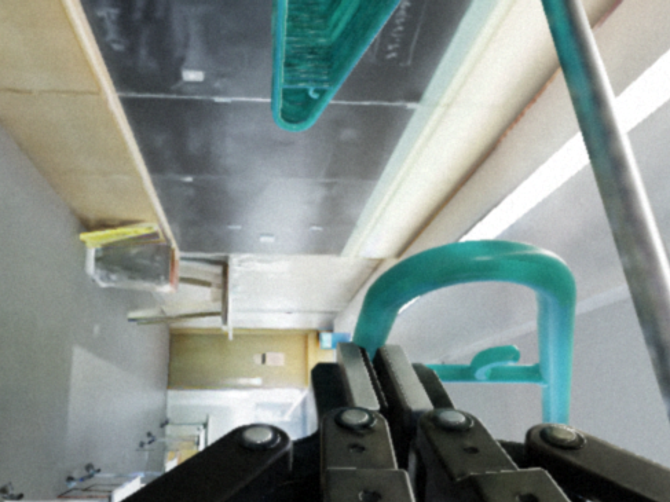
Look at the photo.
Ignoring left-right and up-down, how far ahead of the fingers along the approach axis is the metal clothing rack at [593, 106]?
292 millimeters

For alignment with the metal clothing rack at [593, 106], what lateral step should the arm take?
194 millimeters right

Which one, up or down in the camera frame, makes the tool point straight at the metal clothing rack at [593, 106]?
Up

